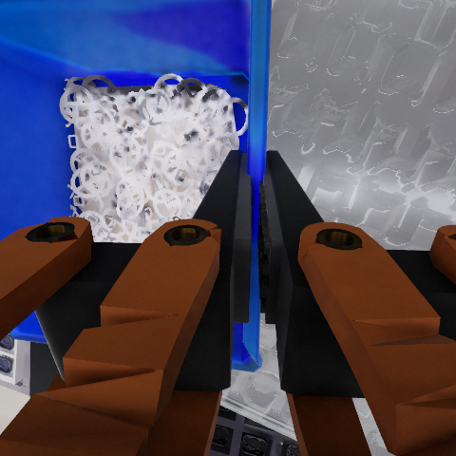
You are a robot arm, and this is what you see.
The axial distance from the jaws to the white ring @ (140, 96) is 4.1 centimetres.
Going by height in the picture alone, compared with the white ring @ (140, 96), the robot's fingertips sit lower.
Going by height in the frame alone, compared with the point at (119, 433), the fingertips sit higher.
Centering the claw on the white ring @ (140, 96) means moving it 5.1 centimetres left and 2.6 centimetres up.
